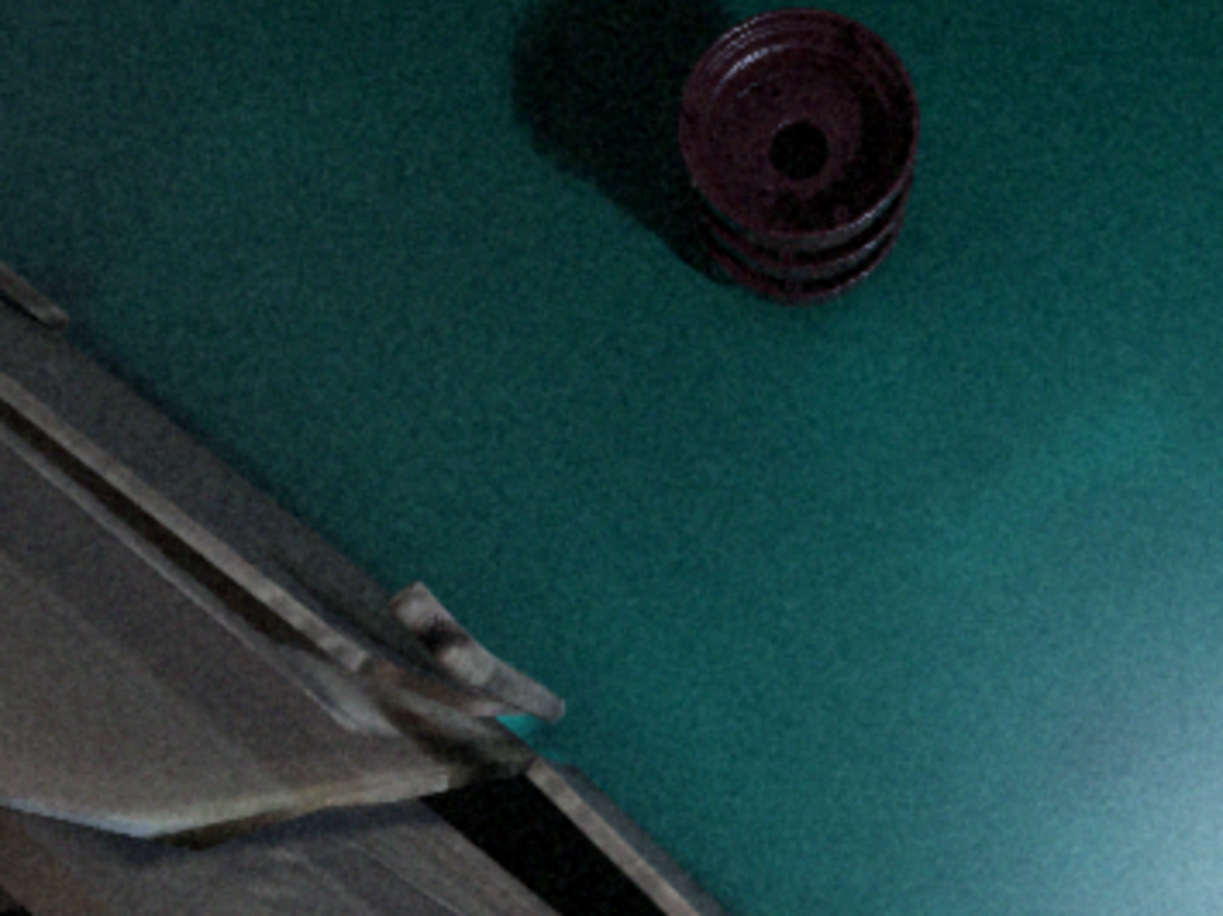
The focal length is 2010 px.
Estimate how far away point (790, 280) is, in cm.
54.5
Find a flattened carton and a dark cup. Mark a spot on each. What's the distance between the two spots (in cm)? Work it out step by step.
Flattened carton: at (167, 738), depth ≈ 28.2 cm
Dark cup: at (831, 63), depth ≈ 51.2 cm
Offset across the image ≈ 16.7 cm
Depth offset = 51.2 - 28.2 = 23.0 cm
Straight-line distance = sqrt(offset across the image^2 + depth offset^2) = sqrt(16.7^2 + 23.0^2) = 28.4 cm
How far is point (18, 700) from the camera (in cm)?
24.8
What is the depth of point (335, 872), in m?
0.28
